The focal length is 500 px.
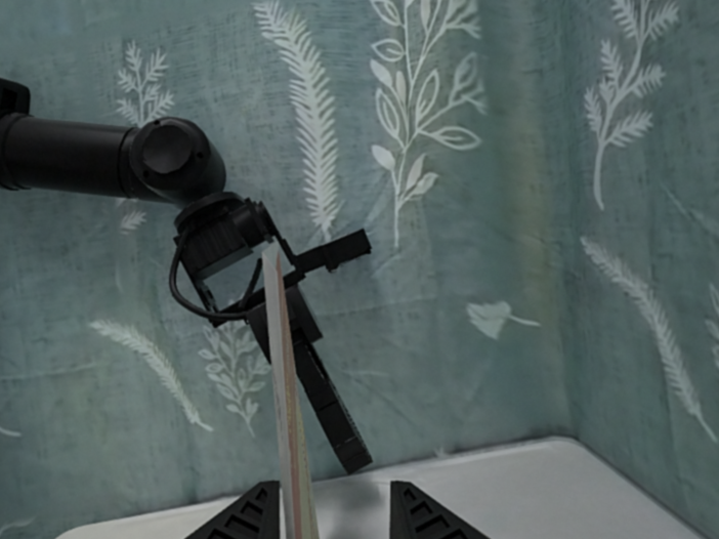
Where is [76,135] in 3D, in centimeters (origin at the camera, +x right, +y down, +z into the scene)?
(-28.0, -13.2, 46.7)

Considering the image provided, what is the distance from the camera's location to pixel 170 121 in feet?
1.49

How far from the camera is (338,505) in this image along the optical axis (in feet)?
1.71

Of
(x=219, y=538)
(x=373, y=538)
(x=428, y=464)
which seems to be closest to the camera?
(x=219, y=538)

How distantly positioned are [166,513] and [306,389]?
0.23 metres

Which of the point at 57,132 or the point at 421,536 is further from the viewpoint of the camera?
the point at 57,132

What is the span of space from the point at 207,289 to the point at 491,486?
34.0cm

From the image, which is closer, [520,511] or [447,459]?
[520,511]

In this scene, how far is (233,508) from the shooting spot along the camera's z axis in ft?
0.34

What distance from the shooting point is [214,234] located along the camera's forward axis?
0.47 m

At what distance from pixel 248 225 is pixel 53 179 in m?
0.21

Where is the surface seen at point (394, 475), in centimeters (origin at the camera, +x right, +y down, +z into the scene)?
(3.6, 22.1, 56.4)

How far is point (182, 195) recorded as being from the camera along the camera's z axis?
1.541 feet

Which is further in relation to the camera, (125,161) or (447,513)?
(125,161)

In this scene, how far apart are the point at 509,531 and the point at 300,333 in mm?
240

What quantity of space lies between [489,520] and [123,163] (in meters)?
0.47

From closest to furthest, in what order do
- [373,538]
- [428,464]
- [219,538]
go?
[219,538] < [373,538] < [428,464]

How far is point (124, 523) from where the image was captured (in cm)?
54.3

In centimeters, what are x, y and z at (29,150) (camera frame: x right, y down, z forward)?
(-32.6, -11.8, 46.3)

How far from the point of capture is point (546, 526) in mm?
450

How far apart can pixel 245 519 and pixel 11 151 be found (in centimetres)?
51.3

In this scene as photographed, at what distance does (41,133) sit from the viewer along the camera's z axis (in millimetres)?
466

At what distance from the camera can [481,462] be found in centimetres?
56.6
